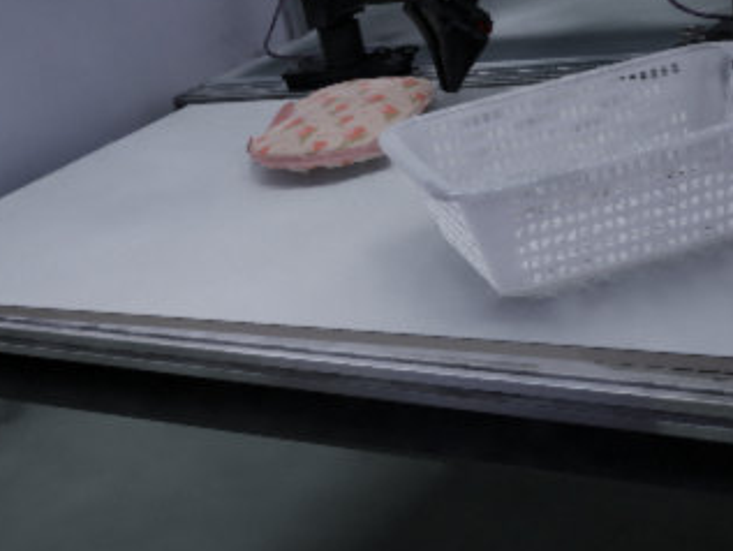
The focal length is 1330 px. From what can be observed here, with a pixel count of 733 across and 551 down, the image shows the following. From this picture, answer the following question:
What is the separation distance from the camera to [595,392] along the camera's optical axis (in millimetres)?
926

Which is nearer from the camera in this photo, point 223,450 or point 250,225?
point 250,225

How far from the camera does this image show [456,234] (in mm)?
1145

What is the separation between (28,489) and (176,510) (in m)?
0.39

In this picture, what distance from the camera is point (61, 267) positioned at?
140.3 centimetres

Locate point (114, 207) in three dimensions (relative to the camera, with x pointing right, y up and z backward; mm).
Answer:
(-301, 82, -1581)

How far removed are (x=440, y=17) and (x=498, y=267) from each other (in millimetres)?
685

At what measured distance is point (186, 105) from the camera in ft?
6.86

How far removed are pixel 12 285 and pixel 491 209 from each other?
590 mm

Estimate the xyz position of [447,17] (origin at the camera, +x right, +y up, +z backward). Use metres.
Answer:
(0.099, 0.316, -1.653)

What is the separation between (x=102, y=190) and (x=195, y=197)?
0.584 ft

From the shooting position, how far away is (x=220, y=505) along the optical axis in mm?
2419

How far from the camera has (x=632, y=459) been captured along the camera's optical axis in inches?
37.52

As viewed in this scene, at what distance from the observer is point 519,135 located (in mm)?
1255

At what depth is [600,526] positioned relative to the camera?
6.930 ft

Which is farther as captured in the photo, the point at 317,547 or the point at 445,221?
the point at 317,547

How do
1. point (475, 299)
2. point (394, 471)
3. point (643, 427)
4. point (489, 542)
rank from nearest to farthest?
1. point (643, 427)
2. point (475, 299)
3. point (489, 542)
4. point (394, 471)
